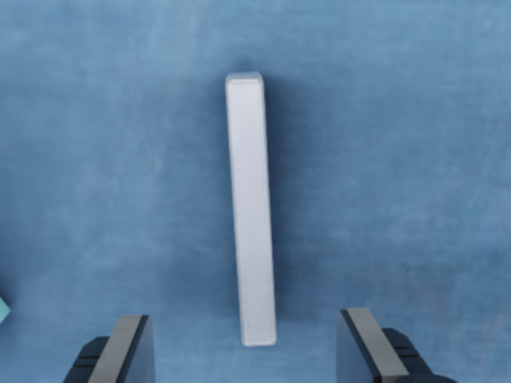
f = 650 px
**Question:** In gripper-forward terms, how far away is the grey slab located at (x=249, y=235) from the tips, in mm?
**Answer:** That'd be 73 millimetres.

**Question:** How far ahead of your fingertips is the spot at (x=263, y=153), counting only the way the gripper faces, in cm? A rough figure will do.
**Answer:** About 7 centimetres.

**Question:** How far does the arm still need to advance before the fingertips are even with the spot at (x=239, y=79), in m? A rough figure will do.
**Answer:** 0.07 metres forward.

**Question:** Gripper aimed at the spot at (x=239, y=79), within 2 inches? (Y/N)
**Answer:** N

